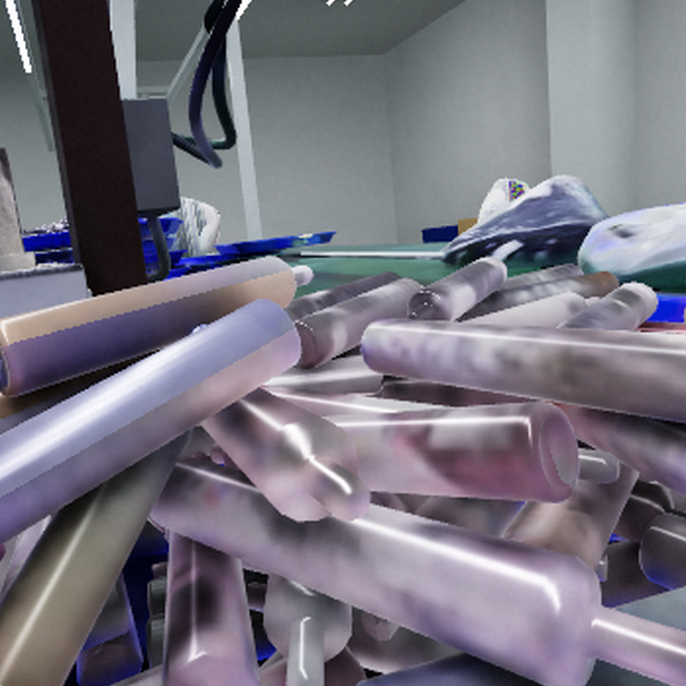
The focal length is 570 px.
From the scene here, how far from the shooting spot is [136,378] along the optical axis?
0.215 ft

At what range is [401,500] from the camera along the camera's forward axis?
0.302 ft

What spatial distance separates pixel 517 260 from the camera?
0.730m

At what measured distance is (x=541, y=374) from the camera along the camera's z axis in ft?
0.278

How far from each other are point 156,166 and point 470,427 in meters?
0.274

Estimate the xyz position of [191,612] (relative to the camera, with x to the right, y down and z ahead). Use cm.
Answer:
(-1.8, 3.1, 6.6)

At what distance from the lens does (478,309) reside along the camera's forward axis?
7.09 inches

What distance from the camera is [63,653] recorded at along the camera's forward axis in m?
0.058

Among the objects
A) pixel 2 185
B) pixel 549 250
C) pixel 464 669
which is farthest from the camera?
pixel 549 250

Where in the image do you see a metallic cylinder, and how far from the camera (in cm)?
[162,305], 8.6 cm

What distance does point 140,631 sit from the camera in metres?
0.109

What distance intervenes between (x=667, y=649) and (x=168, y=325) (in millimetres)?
69

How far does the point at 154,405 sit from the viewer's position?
0.065m

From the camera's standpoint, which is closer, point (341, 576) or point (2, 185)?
point (341, 576)

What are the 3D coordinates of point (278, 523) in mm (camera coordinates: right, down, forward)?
(-8, 21, 66)

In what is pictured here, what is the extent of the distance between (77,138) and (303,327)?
0.220m

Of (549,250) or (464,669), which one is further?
(549,250)

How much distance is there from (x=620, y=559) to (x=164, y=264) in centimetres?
33.2
